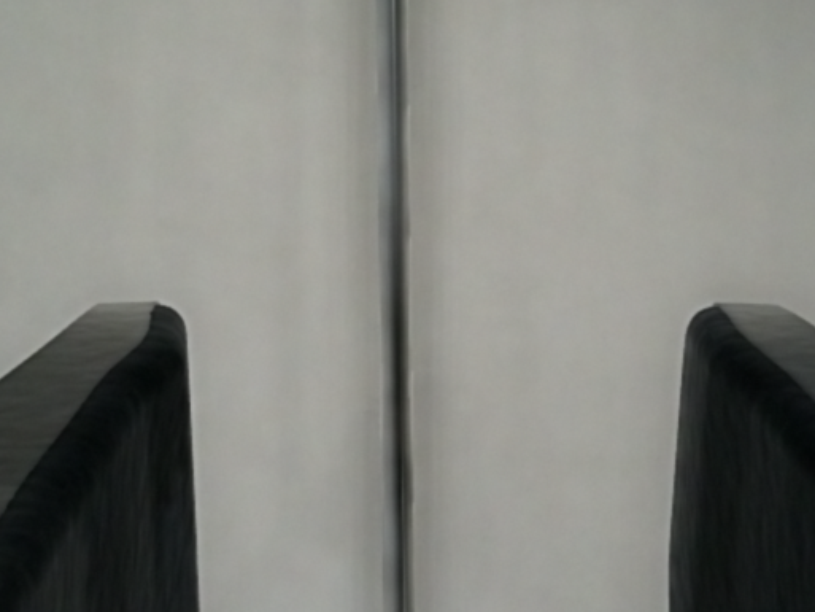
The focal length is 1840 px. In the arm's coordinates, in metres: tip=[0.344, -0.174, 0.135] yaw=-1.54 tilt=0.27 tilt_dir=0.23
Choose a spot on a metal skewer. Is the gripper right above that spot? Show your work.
Metal skewer: pixel (397, 64)
Where the gripper would land: (449, 314)
Gap right in the image ≈ -0.003 m
Gap up in the image ≈ 0.023 m
Image right, in the arm's axes = (cos(yaw), sin(yaw)) = (cos(-1.54), sin(-1.54)) = (0.031, -1.000)
Image up, in the arm's axes = (-sin(yaw), cos(yaw)) = (1.000, 0.031)
Move = gap right × image right + gap up × image up = -0.003 × (0.031, -1.000) + 0.023 × (1.000, 0.031) = (0.023, 0.004) m
Goal = tip + move = (0.344, -0.174) + (0.023, 0.004) = (0.367, -0.170) m
Distance to move = √(0.023² + 0.004²) = 0.023 m
Lined up (within 0.02 m)? 0.023 ≥ 0.02, so no
